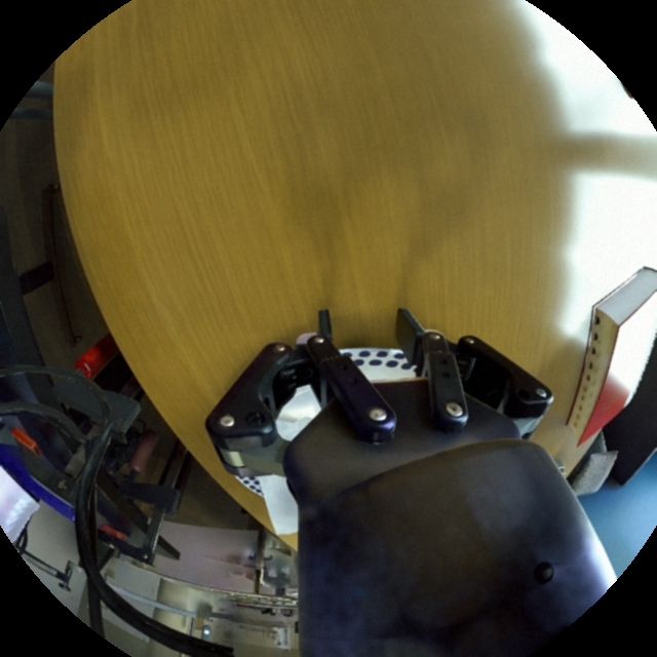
Q1. Which object, point (107, 217) or the red book near (594, 400), has more distance to the camera? Reply in plain English.
A1. Between point (107, 217) and the red book near (594, 400), the more distant from the lens is the red book near (594, 400).

Q2. I want to know how far the red book near (594, 400) is from point (107, 217). Reply in plain English.
A2. The red book near (594, 400) and point (107, 217) sit about 546 millimeters from each other.

Q3. Point (274, 578) is how far from point (297, 161)? Reply in plain English.
A3. As the crow flies, point (297, 161) to point (274, 578) is 1432 millimeters.

Q4. How far does the camera sit from point (279, 381)? Reply in plain English.
A4. Measured from the camera, point (279, 381) is 122 millimeters away.

Q5. How far is point (401, 89) from point (498, 137)? Reply in plain English.
A5. The Euclidean distance from point (401, 89) to point (498, 137) measures 76 millimeters.

Q6. How far away does point (274, 578) sit from the point where this was shot? Reply in plain English.
A6. Along the camera's viewing axis, point (274, 578) is 805 millimeters out.

Q7. Could you estimate how far point (498, 137) is from the camera? Reply in plain English.
A7. Point (498, 137) is at a depth of 123 millimeters.

